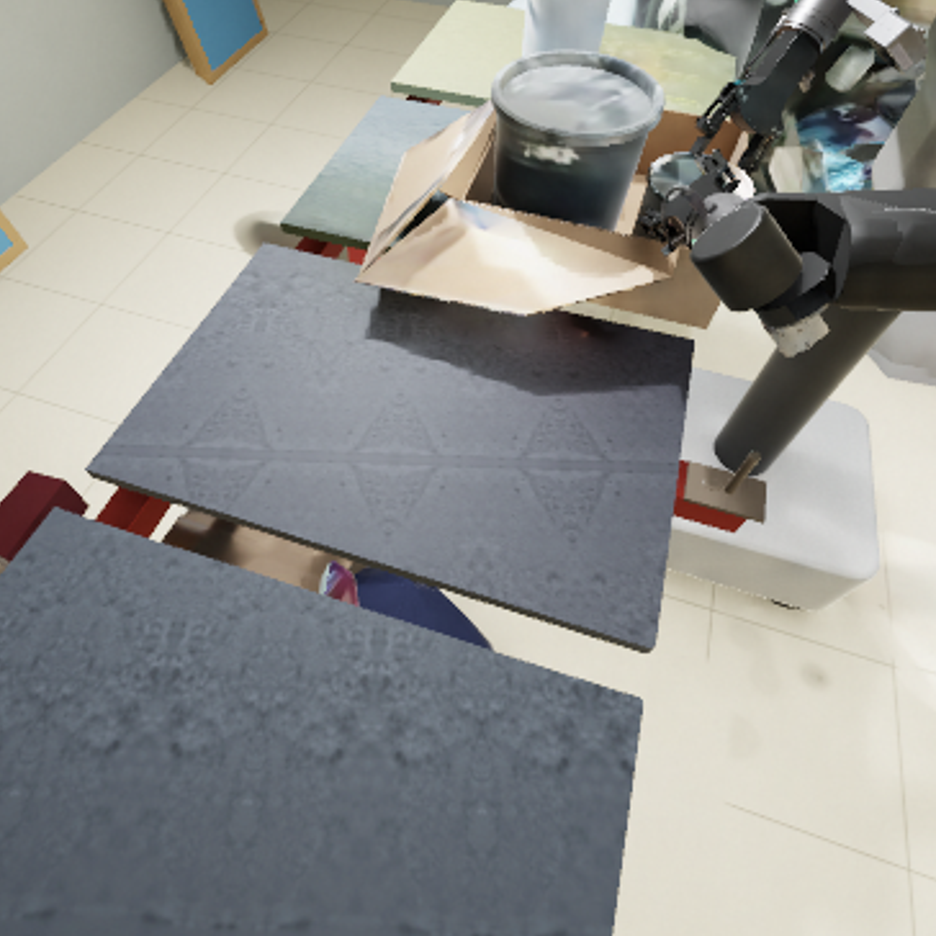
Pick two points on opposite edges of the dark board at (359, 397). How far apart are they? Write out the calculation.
True size ~ 59.5 cm
Endpoints: (185, 342), (674, 498)
Size in the image = sqrt((674 - 185)**2 + (498 - 342)**2) = 513 px
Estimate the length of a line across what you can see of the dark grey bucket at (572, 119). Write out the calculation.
True size ~ 21.3 cm
Endpoints: (552, 218), (587, 51)
Size in the image = sqrt((587 - 552)**2 + (218 - 51)**2) = 171 px
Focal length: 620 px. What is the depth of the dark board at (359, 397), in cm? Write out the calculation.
Distance = focal length * true size / size in the image = 620 * 59.5 / 513 = 71.9 cm
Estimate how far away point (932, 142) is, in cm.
76.6
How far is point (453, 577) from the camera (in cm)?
59.2
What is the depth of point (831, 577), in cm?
127.0
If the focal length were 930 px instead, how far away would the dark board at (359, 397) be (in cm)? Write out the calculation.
Distance = focal length * true size / size in the image = 930 * 59.5 / 513 = 107.9 cm
